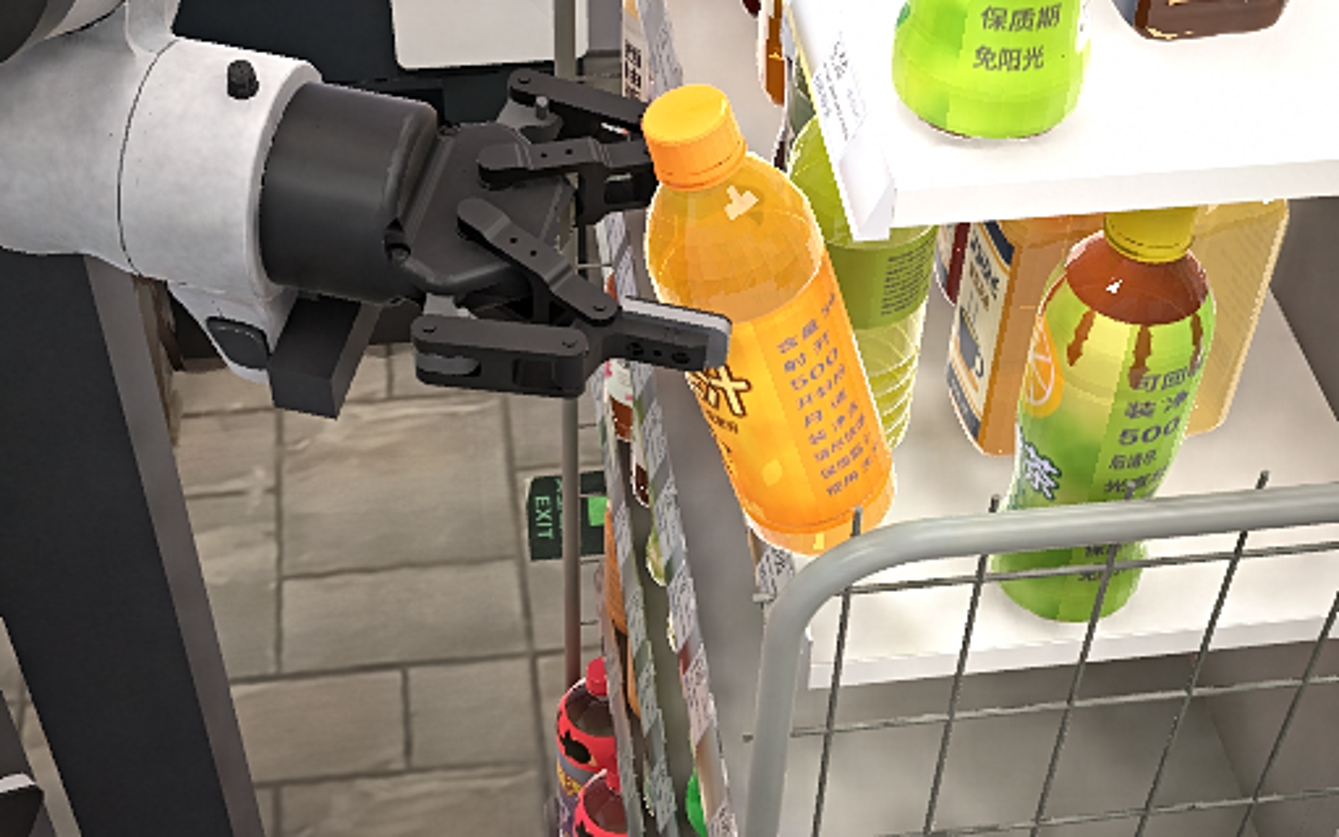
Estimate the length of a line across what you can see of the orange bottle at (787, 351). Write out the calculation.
Actual span ≈ 6.2 cm
Opposite edges: (693, 386), (852, 328)
Apparent span = √((852 − 693)² + (386 − 328)²) = 169 px
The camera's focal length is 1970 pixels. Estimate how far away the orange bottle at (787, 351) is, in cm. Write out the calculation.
Depth = focal length × actual span / apparent span = 1970 × 6.2 / 169 = 72.3 cm
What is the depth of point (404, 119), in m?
0.688
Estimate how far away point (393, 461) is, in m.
2.591
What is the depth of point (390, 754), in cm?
227.3
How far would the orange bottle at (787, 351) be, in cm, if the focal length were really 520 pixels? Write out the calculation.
Depth = focal length × actual span / apparent span = 520 × 6.2 / 169 = 19.1 cm
